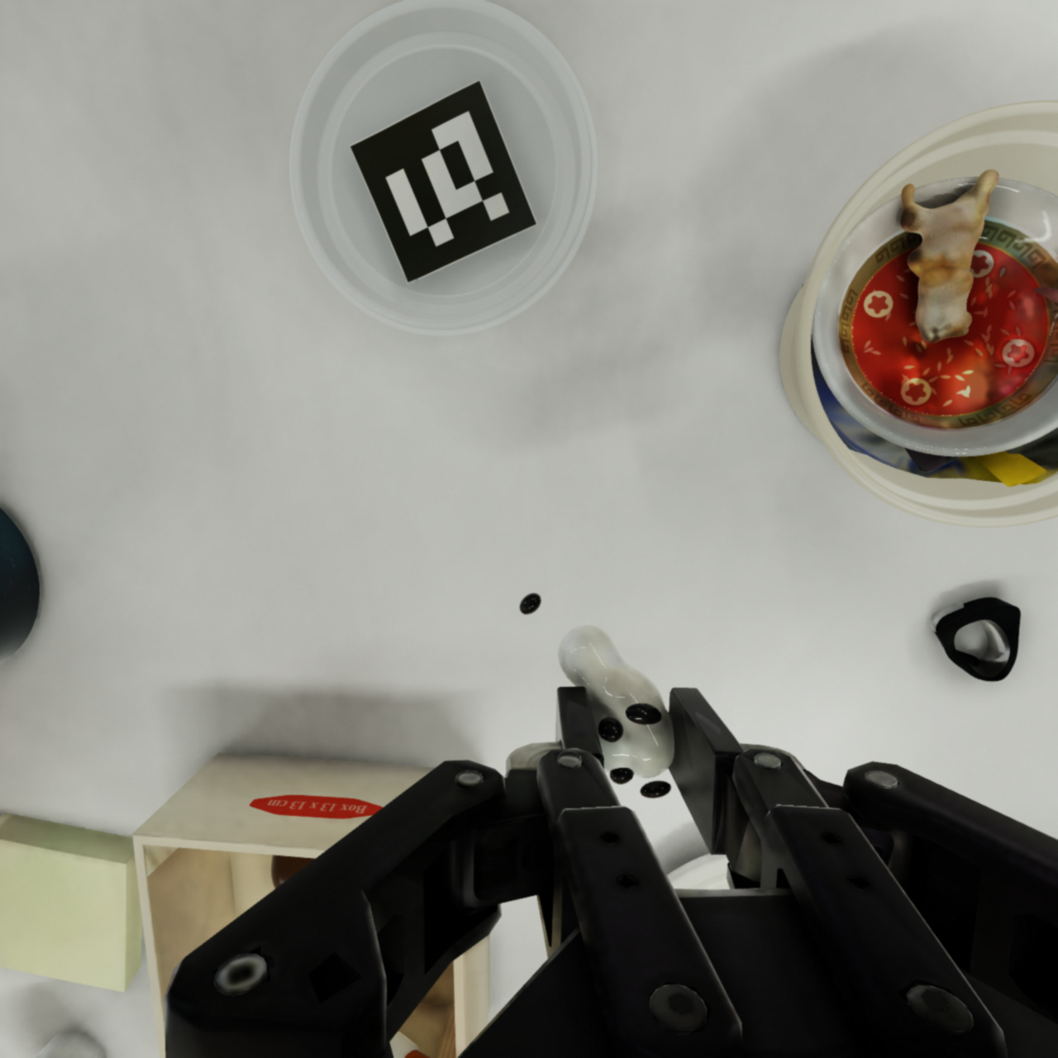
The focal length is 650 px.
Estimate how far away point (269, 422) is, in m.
0.283
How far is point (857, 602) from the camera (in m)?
0.273
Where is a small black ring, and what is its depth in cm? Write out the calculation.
Pixel: (946, 622)
Edges: (971, 676), (976, 599)
Apparent size = √((976 - 971)² + (676 - 599)²) = 77 px
Actual size ≈ 3.1 cm
Depth = focal length × actual size / apparent size = 650 × 3.1 / 77 = 26.2 cm
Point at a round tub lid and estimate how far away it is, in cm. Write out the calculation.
Pixel: (500, 224)
Edges: (289, 168), (598, 168)
Apparent size = 598 - 289 = 309 px
Actual size ≈ 11.9 cm
Depth = focal length × actual size / apparent size = 650 × 11.9 / 309 = 25.0 cm
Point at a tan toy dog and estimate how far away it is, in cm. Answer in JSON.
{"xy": [940, 302], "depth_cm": 19.4}
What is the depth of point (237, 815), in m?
0.269
